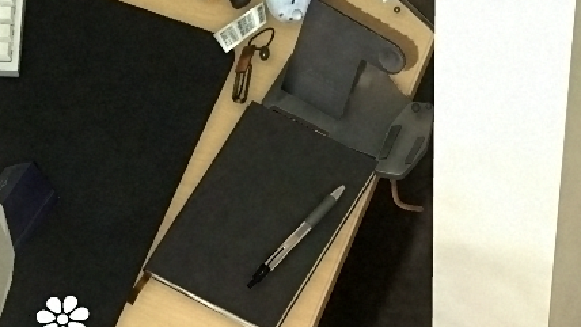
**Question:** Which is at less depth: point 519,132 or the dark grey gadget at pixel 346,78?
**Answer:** Point 519,132

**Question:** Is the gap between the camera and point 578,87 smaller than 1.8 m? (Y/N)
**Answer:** N

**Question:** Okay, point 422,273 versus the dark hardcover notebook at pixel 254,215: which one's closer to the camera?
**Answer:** The dark hardcover notebook at pixel 254,215

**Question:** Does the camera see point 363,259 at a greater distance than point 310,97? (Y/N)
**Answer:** Y

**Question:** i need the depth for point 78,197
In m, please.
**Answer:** 3.75 m

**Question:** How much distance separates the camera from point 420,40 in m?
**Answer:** 3.82 m

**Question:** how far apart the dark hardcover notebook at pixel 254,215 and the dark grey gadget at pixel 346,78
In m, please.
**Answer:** 0.16 m

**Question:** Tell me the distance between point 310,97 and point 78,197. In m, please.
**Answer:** 0.25 m

